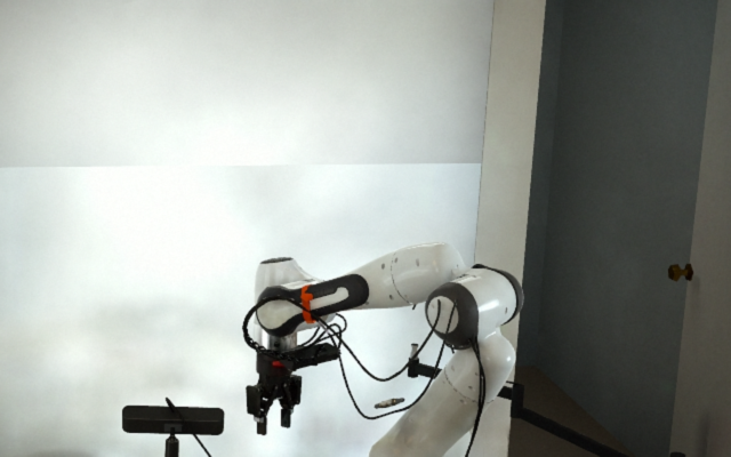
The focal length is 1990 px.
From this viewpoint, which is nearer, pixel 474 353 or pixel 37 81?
pixel 474 353

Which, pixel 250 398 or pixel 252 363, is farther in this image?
pixel 252 363

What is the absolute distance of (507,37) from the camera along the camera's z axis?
4387 mm

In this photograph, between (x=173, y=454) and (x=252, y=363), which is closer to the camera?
(x=173, y=454)

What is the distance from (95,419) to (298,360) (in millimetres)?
716

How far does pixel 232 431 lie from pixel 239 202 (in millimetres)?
529

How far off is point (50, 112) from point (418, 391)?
1075 mm

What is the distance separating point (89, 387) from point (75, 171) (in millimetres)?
486

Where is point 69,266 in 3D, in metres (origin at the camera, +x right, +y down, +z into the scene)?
(-0.633, 0.082, 4.243)

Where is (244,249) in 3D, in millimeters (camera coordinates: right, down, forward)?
(-264, 46, 4346)

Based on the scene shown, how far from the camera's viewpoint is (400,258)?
3679mm

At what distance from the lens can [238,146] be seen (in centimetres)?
427.9

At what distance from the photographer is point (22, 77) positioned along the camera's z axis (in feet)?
13.473

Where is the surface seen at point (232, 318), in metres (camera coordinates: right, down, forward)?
(-0.293, 0.198, 4.380)

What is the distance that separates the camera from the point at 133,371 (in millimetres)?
4347

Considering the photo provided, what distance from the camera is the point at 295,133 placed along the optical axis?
4.308m

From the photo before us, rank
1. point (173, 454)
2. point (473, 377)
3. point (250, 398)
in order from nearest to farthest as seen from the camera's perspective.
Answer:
point (173, 454), point (473, 377), point (250, 398)

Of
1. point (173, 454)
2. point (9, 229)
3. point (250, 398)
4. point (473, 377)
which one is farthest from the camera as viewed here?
point (9, 229)

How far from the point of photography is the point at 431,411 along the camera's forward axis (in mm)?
3672

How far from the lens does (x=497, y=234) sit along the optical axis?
14.787 feet

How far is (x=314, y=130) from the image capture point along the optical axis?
4319 millimetres

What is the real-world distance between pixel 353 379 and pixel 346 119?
606 mm

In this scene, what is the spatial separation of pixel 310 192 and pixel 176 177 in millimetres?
301
